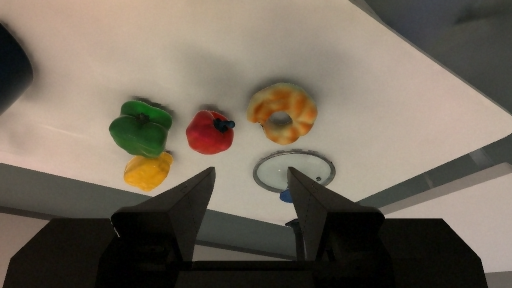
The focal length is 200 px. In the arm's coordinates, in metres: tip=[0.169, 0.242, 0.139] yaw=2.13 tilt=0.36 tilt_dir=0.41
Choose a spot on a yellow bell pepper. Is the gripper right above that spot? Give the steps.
Yellow bell pepper: pixel (152, 173)
Going straight down, the gripper lands at: (258, 75)
Offset right in the image ≈ -0.189 m
Offset up in the image ≈ -0.172 m
Image right, in the arm's axes = (cos(yaw), sin(yaw)) = (cos(2.13), sin(2.13)) = (-0.531, 0.848)
Image up, in the arm's axes = (-sin(yaw), cos(yaw)) = (-0.848, -0.531)
Move = offset right · image right + offset up · image up = -0.189 · (-0.531, 0.848) + (-0.172) · (-0.848, -0.531) = (0.246, -0.069) m
Goal = tip + move = (0.169, 0.242) + (0.246, -0.069) = (0.415, 0.173) m
Distance to move = √(0.246² + (-0.069)²) = 0.255 m
Lined up (within 0.02 m)? 0.255 ≥ 0.02, so no
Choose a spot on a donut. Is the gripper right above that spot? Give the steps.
Donut: pixel (283, 93)
Going straight down, the gripper lands at: (258, 75)
Offset right in the image ≈ 0.033 m
Offset up in the image ≈ -0.012 m
Image right, in the arm's axes = (cos(yaw), sin(yaw)) = (cos(2.13), sin(2.13)) = (-0.531, 0.848)
Image up, in the arm's axes = (-sin(yaw), cos(yaw)) = (-0.848, -0.531)
Move = offset right · image right + offset up · image up = 0.033 · (-0.531, 0.848) + (-0.012) · (-0.848, -0.531) = (-0.007, 0.034) m
Goal = tip + move = (0.169, 0.242) + (-0.007, 0.034) = (0.162, 0.276) m
Distance to move = √((-0.007)² + 0.034²) = 0.035 m
Lined up (within 0.02 m)? 0.035 ≥ 0.02, so no
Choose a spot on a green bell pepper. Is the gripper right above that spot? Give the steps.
Green bell pepper: pixel (149, 137)
Going straight down, the gripper lands at: (258, 75)
Offset right in the image ≈ -0.140 m
Offset up in the image ≈ -0.055 m
Image right, in the arm's axes = (cos(yaw), sin(yaw)) = (cos(2.13), sin(2.13)) = (-0.531, 0.848)
Image up, in the arm's axes = (-sin(yaw), cos(yaw)) = (-0.848, -0.531)
Move = offset right · image right + offset up · image up = -0.140 · (-0.531, 0.848) + (-0.055) · (-0.848, -0.531) = (0.121, -0.090) m
Goal = tip + move = (0.169, 0.242) + (0.121, -0.090) = (0.290, 0.152) m
Distance to move = √(0.121² + (-0.090)²) = 0.151 m
Lined up (within 0.02 m)? 0.151 ≥ 0.02, so no
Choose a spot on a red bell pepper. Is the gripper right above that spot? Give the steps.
Red bell pepper: pixel (205, 128)
Going straight down, the gripper lands at: (258, 75)
Offset right in the image ≈ -0.067 m
Offset up in the image ≈ -0.047 m
Image right, in the arm's axes = (cos(yaw), sin(yaw)) = (cos(2.13), sin(2.13)) = (-0.531, 0.848)
Image up, in the arm's axes = (-sin(yaw), cos(yaw)) = (-0.848, -0.531)
Move = offset right · image right + offset up · image up = -0.067 · (-0.531, 0.848) + (-0.047) · (-0.848, -0.531) = (0.075, -0.032) m
Goal = tip + move = (0.169, 0.242) + (0.075, -0.032) = (0.244, 0.210) m
Distance to move = √(0.075² + (-0.032)²) = 0.082 m
Lined up (within 0.02 m)? 0.082 ≥ 0.02, so no
